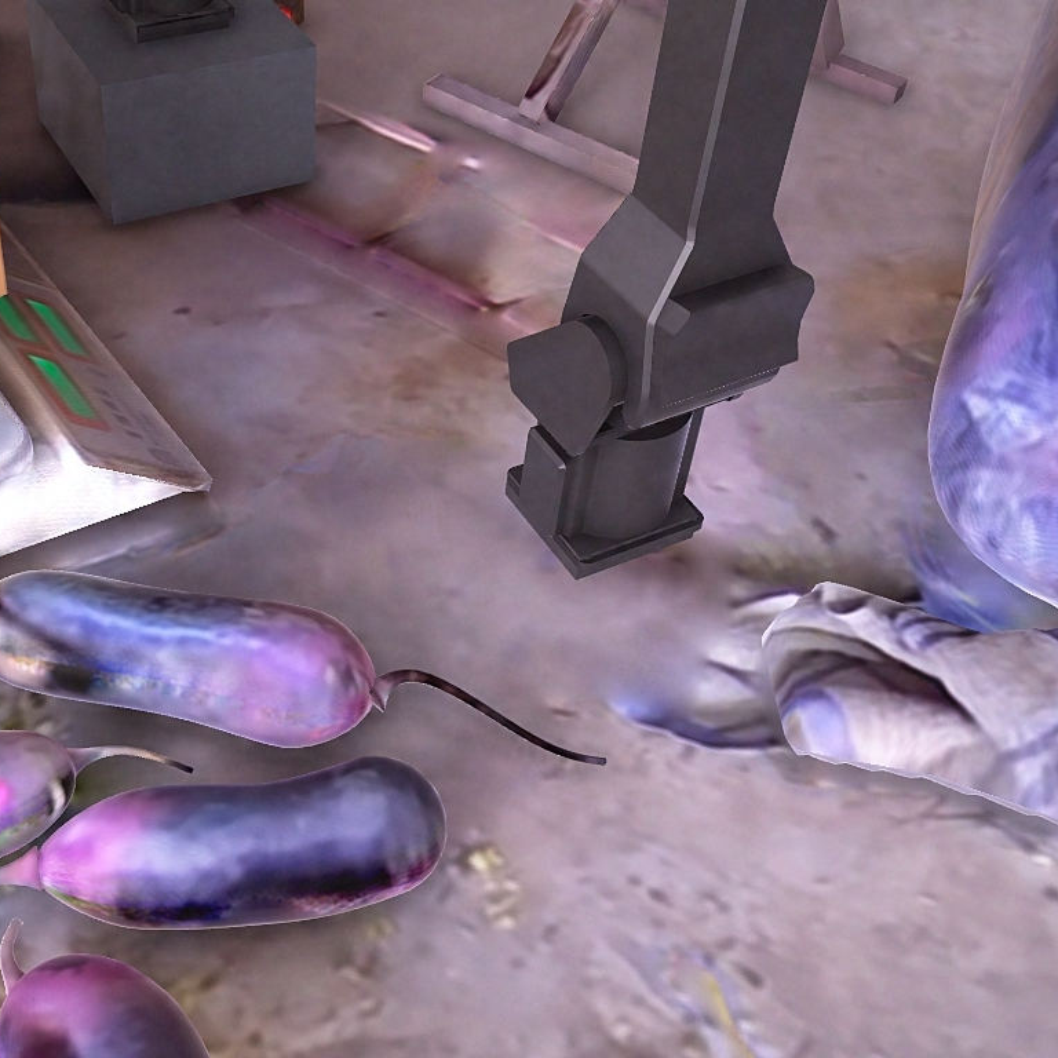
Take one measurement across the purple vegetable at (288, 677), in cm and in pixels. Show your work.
True size: about 6.4 cm
Edges: (273, 745), (304, 606)
Apparent size = sqrt((304 - 273)^2 + (745 - 606)^2) = 142 px
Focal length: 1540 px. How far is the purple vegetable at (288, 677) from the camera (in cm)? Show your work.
Depth = focal length * true size / apparent size = 1540 * 6.4 / 142 = 69.4 cm
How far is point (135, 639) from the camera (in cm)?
66.9
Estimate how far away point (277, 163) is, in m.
1.003
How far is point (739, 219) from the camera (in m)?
0.535
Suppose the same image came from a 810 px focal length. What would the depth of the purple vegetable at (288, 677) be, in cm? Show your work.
Depth = focal length * true size / apparent size = 810 * 6.4 / 142 = 36.5 cm
